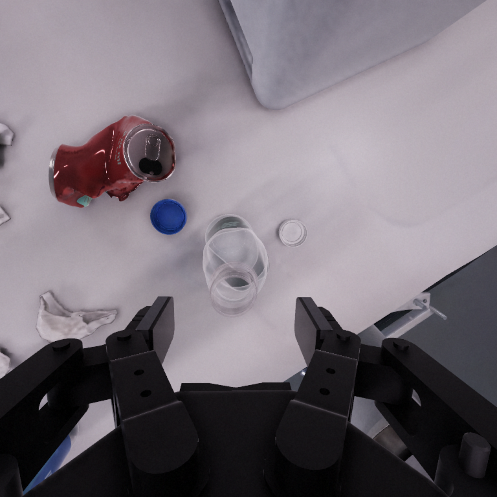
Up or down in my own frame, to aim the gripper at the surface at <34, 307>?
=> down
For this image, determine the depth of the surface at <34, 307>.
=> ~362 millimetres
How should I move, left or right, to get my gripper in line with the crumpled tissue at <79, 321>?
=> left
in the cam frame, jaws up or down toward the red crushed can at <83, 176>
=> up
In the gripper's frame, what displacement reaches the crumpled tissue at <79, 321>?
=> 189 millimetres left, 100 millimetres down, 201 millimetres forward
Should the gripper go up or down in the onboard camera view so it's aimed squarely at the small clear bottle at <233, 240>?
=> up
